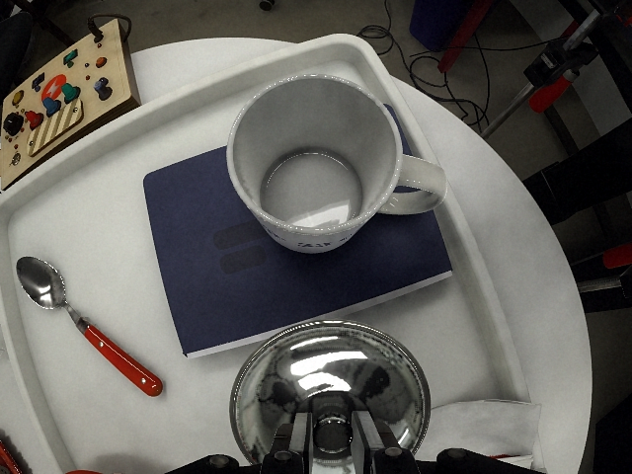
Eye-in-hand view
Let me know the depth of the red-handled utensil @ (31, 276).
Options: 9 inches | 32 inches | 17 inches | 5 inches
9 inches

Quick one: the spot at (201, 155) or the spot at (516, 167), which is farther out from the camera?
Options: the spot at (201, 155) | the spot at (516, 167)
the spot at (516, 167)

How far does the white mug @ (313, 124) sit from the red-handled utensil @ (31, 276)?
Options: 21 inches | 12 inches
12 inches

Depth comparison between the spot at (492, 373) and the spot at (491, 59): which is farther?
Options: the spot at (491, 59) | the spot at (492, 373)
the spot at (491, 59)

